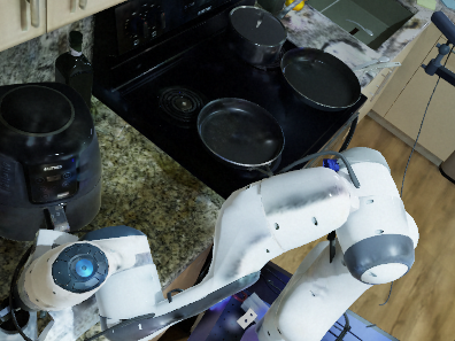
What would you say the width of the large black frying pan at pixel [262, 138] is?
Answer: about 0.9 feet
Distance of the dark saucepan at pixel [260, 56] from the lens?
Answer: about 5.8 feet
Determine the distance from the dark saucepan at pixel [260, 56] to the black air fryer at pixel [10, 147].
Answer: about 3.3 feet
